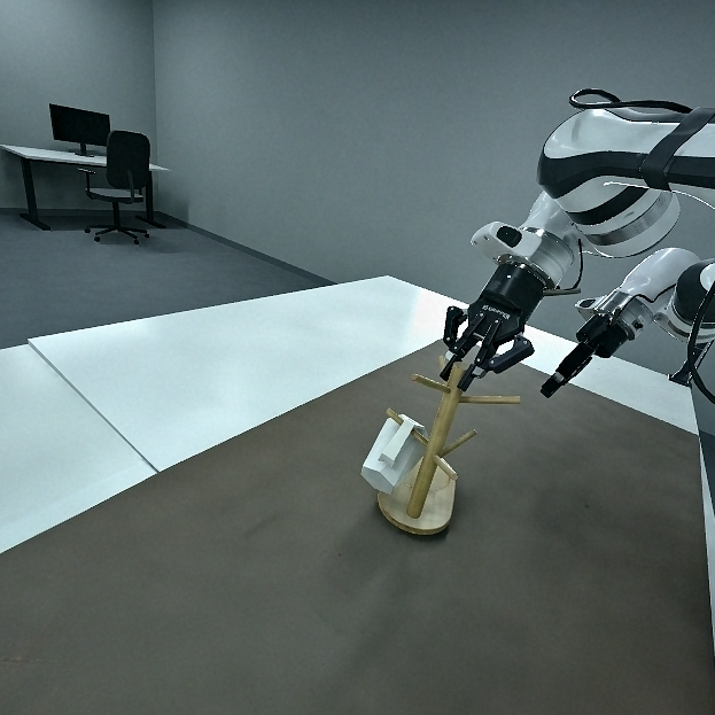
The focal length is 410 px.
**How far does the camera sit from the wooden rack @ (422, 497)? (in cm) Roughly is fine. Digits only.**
65

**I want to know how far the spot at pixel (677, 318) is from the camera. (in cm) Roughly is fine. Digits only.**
70

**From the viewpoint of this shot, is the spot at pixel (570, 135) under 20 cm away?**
no

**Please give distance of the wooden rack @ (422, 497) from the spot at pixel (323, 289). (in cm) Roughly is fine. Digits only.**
126

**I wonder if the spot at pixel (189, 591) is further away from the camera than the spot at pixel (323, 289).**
no

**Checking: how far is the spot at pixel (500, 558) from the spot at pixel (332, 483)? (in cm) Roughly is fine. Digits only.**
31

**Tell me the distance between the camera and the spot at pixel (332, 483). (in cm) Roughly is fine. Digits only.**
75

